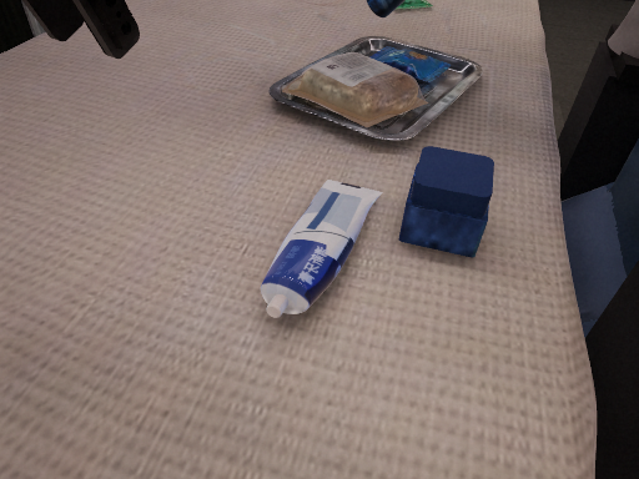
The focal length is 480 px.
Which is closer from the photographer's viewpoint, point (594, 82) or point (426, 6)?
point (594, 82)

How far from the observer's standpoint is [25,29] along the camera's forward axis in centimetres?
108.5

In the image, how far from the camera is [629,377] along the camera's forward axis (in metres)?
0.394

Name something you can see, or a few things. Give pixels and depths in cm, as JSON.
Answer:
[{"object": "packaged food", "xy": [351, 80], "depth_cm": 52.2}, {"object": "dark blue box", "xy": [439, 198], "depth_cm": 36.2}]

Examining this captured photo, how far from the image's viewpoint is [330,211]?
39.2 cm

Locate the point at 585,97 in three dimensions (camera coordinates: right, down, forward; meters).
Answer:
(0.424, -0.225, 0.763)

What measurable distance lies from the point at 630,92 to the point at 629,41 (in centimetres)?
6.9

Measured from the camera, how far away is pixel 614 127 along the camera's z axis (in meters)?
0.710

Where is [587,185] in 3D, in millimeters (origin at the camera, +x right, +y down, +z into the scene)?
(435, -88, 780)

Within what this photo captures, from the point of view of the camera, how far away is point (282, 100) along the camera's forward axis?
543 mm

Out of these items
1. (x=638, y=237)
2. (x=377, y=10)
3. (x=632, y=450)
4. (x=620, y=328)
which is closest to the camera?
(x=632, y=450)

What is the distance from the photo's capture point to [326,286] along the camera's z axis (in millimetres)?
335

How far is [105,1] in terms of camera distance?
0.229 metres

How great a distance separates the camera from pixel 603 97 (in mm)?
689

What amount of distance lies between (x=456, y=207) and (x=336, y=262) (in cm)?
10.1

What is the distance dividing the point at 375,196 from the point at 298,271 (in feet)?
0.482

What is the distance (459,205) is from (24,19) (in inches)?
45.33

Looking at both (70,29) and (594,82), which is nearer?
(70,29)
